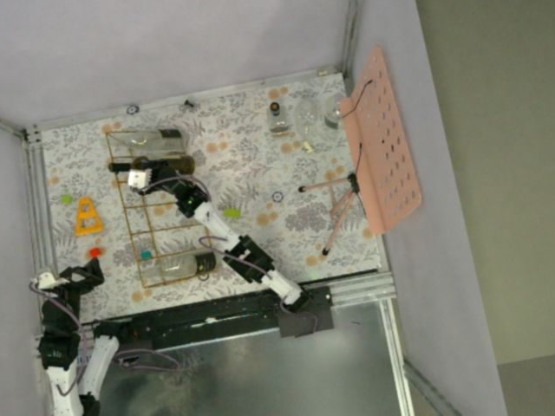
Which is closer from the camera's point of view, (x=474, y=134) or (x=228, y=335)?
(x=228, y=335)

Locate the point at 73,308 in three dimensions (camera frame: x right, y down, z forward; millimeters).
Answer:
(-529, 262, 1363)

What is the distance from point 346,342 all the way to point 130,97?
1125mm

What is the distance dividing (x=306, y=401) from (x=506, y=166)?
1.551 metres

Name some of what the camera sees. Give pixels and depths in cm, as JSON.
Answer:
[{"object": "pink music stand", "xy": [360, 146], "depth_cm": 135.9}, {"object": "clear bottle", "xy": [173, 137], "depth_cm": 176.4}]

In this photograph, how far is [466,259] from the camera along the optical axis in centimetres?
85.9

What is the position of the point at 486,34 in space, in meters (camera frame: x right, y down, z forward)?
(1.058, -0.883, 2.602)

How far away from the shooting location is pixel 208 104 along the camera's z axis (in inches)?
73.64

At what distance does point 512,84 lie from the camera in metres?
2.560

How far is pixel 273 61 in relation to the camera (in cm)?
174.1

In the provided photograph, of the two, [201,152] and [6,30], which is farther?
[201,152]

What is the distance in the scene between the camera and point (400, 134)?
3.767 feet

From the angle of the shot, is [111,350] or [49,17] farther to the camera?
[111,350]

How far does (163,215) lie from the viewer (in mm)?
1833

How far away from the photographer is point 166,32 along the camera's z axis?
142.6 centimetres

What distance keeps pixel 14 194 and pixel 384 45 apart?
1.397 metres

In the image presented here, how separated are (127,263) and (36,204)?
16.00 inches

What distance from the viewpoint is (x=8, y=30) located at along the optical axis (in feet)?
4.230
